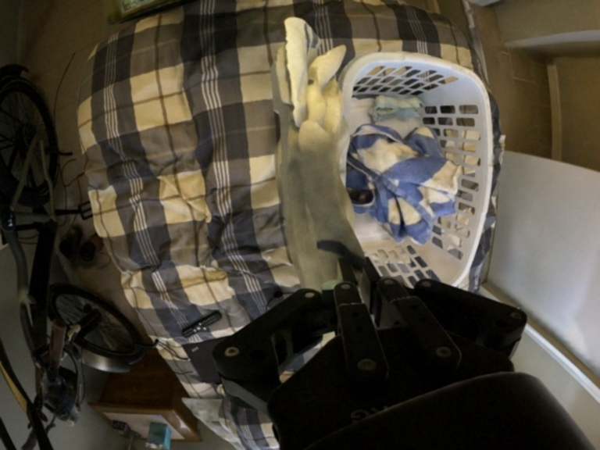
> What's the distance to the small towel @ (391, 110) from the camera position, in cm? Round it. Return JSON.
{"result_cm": 62}
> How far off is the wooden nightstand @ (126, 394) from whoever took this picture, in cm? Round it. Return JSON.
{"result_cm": 112}
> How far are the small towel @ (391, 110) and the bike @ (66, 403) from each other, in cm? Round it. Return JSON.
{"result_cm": 145}
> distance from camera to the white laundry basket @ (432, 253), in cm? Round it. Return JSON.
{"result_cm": 73}
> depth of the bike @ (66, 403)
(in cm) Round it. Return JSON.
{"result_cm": 51}
